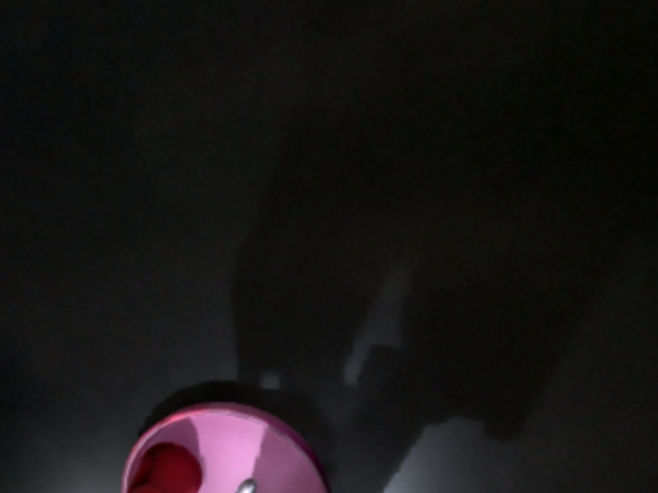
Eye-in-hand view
From the camera, how far is the surface at column 209, row 466? [centimeters] Format: JSON
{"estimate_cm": 16.1}
Distance between the surface at column 209, row 466 and the surface at column 244, row 433 please
[centimeters] Format: JSON
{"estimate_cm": 1.6}
How far is it from the surface at column 132, row 457 over to the surface at column 165, row 471? [centimeters] Format: JSON
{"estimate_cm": 1.4}
what's the real distance the surface at column 264, row 464 to the surface at column 281, row 447
[centimeters] Format: JSON
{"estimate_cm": 0.8}
Guess how far the surface at column 165, row 471 is from the lens. [centimeters] Format: JSON
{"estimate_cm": 14.8}
From the camera, how far is the surface at column 244, row 433? [centimeters] Format: JSON
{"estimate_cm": 15.8}
Let me know the depth of the surface at column 132, row 457. [centimeters] Format: JSON
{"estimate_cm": 15.5}
I'm checking: the surface at column 264, row 464 further than 10 cm from the camera? Format: JSON
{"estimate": true}
